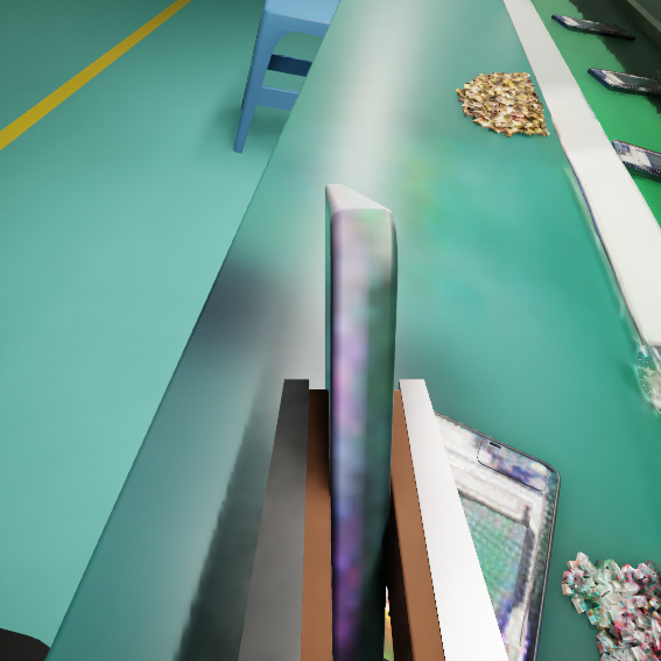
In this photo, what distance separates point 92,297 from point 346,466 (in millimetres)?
1432

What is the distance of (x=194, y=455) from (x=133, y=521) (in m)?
0.040

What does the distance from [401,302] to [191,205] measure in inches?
58.76

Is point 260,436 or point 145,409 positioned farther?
point 145,409

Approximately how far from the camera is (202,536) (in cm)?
23.2

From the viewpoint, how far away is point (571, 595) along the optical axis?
245 mm

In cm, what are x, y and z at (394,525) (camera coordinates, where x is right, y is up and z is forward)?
(0.8, -2.3, 6.6)

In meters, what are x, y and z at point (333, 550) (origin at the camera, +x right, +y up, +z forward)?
(0.000, -0.028, 0.070)

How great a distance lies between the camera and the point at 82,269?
1.435m

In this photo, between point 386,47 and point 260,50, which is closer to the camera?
point 386,47

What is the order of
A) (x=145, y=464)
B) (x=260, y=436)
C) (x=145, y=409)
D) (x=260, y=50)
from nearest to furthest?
(x=145, y=464) < (x=260, y=436) < (x=145, y=409) < (x=260, y=50)

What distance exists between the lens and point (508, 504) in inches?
10.43

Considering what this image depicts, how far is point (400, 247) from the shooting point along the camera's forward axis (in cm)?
42.0

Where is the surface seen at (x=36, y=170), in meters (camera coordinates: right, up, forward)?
(-0.891, 0.484, 1.710)

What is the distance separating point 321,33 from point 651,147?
1359 millimetres

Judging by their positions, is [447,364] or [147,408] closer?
[447,364]

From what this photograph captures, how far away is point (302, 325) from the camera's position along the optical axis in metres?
0.337

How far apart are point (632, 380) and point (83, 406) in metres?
1.055

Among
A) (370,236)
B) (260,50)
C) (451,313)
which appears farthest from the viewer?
(260,50)

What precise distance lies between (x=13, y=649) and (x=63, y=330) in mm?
854

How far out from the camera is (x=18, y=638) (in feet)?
1.801

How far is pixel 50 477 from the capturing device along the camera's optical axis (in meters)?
1.019

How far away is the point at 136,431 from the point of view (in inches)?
44.26
